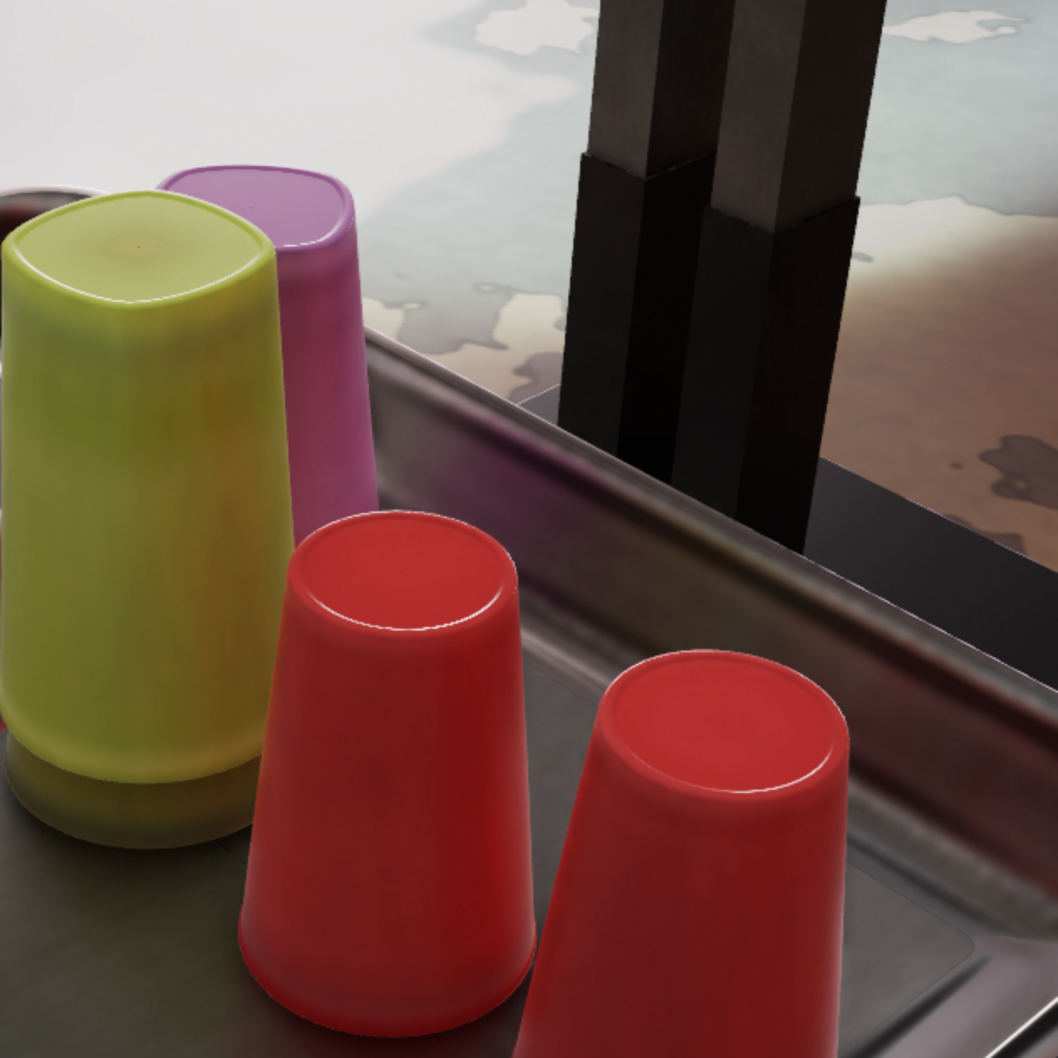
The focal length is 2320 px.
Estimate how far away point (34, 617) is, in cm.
57.1
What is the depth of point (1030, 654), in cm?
157.0
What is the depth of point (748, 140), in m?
1.272
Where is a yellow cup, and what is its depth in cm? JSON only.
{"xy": [166, 560], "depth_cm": 55.1}
